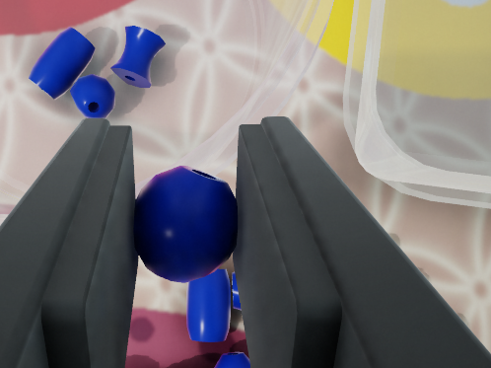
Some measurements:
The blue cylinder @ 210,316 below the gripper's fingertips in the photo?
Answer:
yes
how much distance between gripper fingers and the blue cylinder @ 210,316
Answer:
about 9.8 centimeters
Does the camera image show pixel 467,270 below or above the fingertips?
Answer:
below
